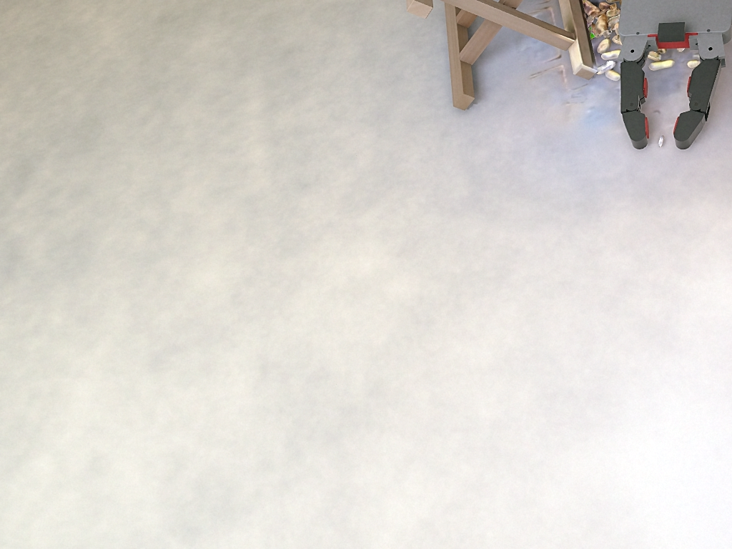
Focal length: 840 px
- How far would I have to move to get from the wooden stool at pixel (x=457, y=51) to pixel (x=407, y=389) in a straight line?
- ~0.68 metres
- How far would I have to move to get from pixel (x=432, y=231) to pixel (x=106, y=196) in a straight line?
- ~0.76 metres
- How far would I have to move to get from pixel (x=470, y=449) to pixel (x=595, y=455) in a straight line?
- ~0.18 metres
